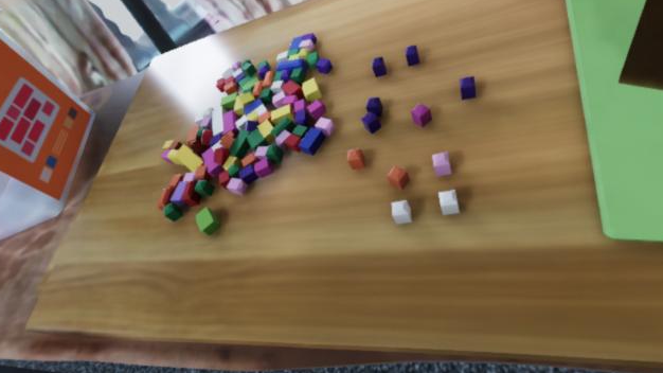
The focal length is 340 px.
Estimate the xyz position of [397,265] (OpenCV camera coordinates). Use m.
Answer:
(0.033, 0.039, 0.171)

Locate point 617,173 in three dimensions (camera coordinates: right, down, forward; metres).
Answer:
(0.126, -0.006, 0.150)

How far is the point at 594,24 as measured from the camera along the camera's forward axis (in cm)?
19.5

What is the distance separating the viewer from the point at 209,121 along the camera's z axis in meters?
0.288

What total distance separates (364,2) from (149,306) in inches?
11.73

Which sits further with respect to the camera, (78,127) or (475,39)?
(78,127)

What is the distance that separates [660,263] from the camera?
0.432 ft

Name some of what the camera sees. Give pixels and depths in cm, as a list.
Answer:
- loose green brick (286,121): 24.4 cm
- orange brick (396,179): 18.4 cm
- loose blue brick (317,137): 22.8 cm
- loose yellow brick (189,161): 26.3 cm

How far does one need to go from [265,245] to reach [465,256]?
0.114 metres

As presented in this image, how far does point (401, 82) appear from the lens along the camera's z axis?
237 mm

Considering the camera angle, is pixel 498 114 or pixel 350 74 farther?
pixel 350 74

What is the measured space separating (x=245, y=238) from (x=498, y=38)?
0.210 meters

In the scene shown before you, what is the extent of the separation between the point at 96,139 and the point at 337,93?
0.323 metres

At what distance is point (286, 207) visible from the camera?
21.8 cm

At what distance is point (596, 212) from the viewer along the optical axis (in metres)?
0.149

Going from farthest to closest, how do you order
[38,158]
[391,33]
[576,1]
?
[38,158] → [391,33] → [576,1]

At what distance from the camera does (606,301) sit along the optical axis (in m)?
0.132

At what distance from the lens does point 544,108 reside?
7.27 inches
